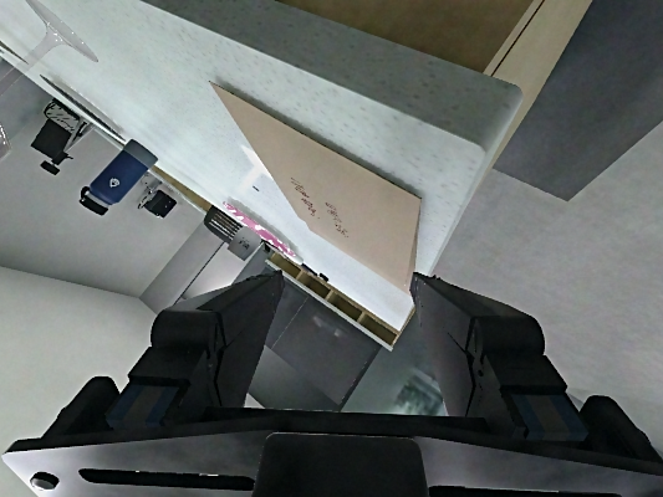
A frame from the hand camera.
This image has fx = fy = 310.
the depth at the pink plate at (251,225)?
Answer: Approx. 87.8 centimeters.
In this picture, how far from the camera is the blue water bottle at (100,190)?
Answer: Approx. 92.6 centimeters.
Tell me the distance from the viewpoint to the flat tan sheet at (375,206).
Answer: Approx. 22.1 centimeters.
Work out how far the dark round plate at (90,107) is from the camera's viewpoint.
Answer: Approx. 82.5 centimeters.
How far does the camera sit from pixel (286,97)?
Answer: Approx. 17.8 centimeters.
From the viewpoint of this shot, is pixel (250,300) under 30 centimeters away? (Y/N)
Answer: Y.
i need the depth for pixel (539,346)
Answer: Approx. 8.7 centimeters.
I'm checking: pixel (540,215) further than 100 centimeters from the camera? (Y/N)
Answer: Y.
